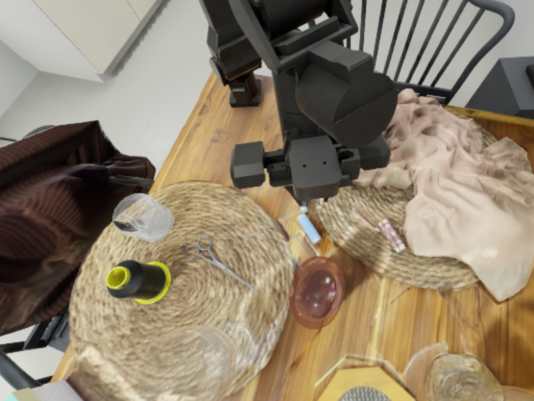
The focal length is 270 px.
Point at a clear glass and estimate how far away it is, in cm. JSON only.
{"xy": [173, 379], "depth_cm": 30.3}
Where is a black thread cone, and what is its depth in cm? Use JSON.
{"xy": [126, 283], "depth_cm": 37.0}
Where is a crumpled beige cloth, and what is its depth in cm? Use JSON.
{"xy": [505, 224], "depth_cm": 39.0}
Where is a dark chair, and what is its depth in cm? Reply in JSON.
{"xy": [509, 17], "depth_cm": 60.6}
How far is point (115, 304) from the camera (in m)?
0.43
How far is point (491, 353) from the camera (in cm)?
38.0
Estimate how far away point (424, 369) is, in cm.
37.8
